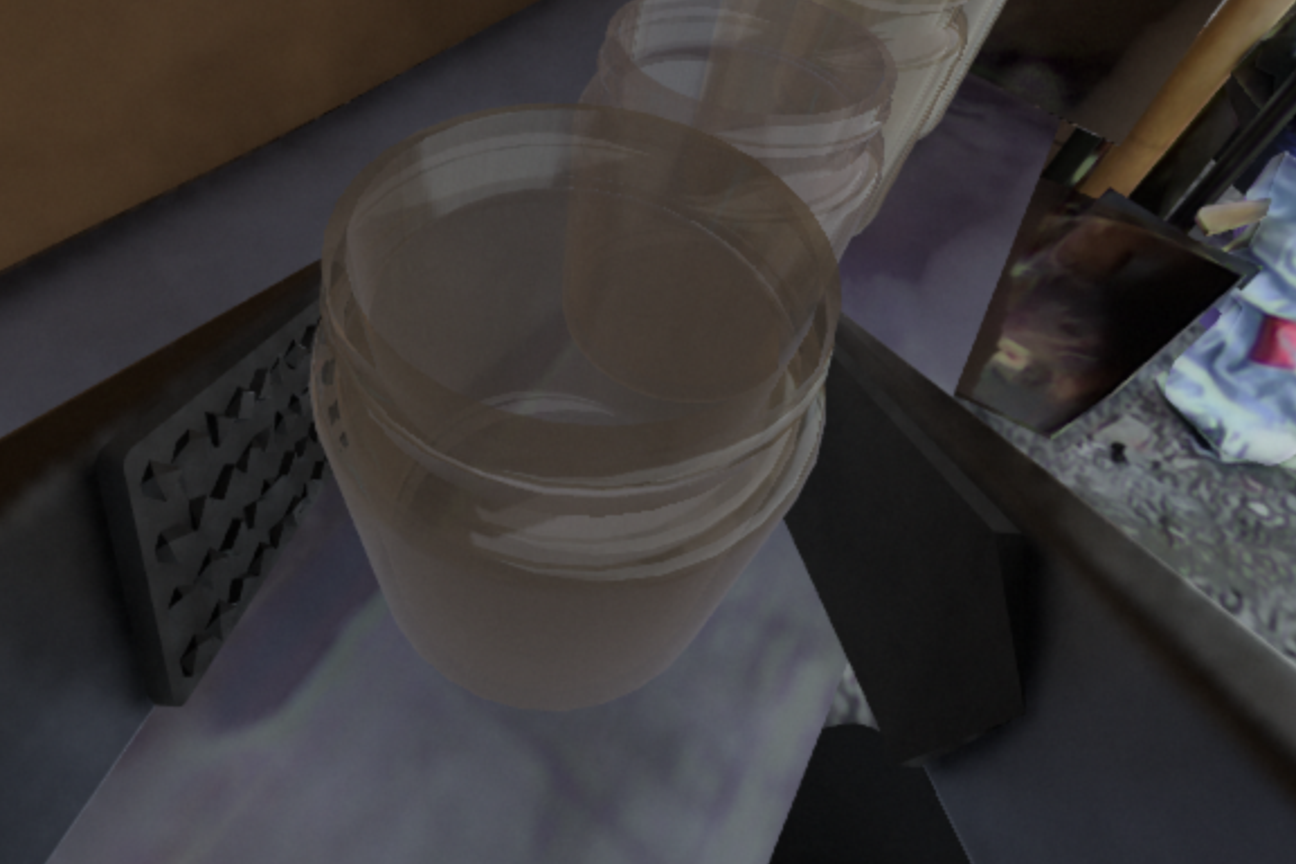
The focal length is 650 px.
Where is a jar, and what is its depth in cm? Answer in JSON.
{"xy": [536, 536], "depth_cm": 5.6}
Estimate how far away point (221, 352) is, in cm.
6.0
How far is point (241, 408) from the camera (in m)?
0.06
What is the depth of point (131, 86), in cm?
16.3
